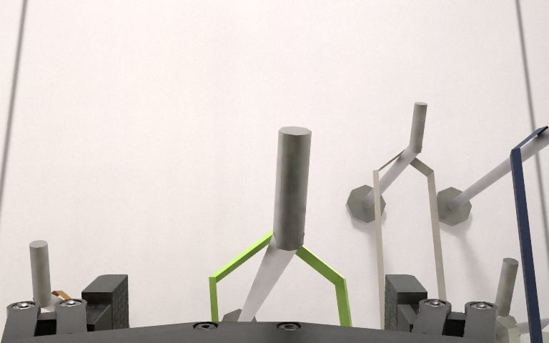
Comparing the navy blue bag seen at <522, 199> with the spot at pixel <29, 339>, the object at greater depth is the navy blue bag seen at <522, 199>.
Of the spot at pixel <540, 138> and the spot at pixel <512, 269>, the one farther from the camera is the spot at pixel <540, 138>.
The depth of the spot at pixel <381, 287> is 403 millimeters.
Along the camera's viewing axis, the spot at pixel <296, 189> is 159 millimeters out.
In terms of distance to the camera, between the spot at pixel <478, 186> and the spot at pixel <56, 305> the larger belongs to the spot at pixel <478, 186>.
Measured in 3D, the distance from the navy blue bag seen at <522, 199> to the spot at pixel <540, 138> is 41 millimeters.
